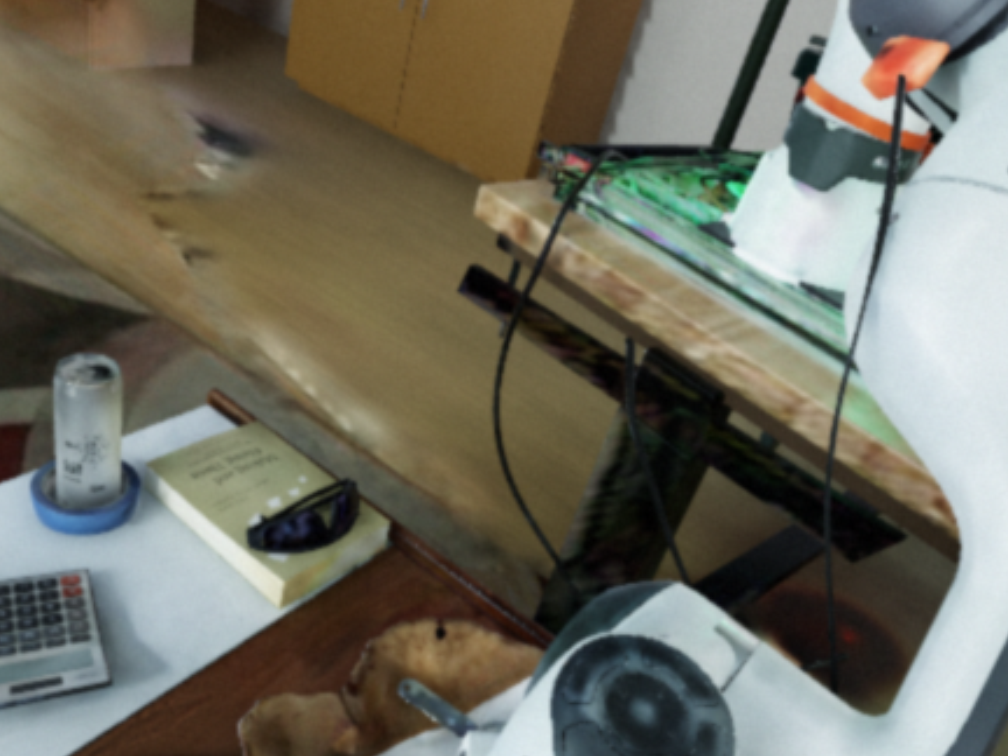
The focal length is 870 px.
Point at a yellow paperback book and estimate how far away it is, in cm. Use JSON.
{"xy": [204, 474], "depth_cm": 87.1}
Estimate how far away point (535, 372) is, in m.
2.12
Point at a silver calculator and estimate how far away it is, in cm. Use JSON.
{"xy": [61, 633], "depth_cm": 70.1}
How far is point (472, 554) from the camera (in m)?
1.51
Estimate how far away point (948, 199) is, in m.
0.37
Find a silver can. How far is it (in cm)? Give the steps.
Location: (85, 423)
Endpoints: (87, 352), (87, 508)
Apparent size = 508 - 352 = 156 px
Actual size ~ 14.6 cm
Distance = focal length * actual size / apparent size = 870 * 14.6 / 156 = 81.4 cm
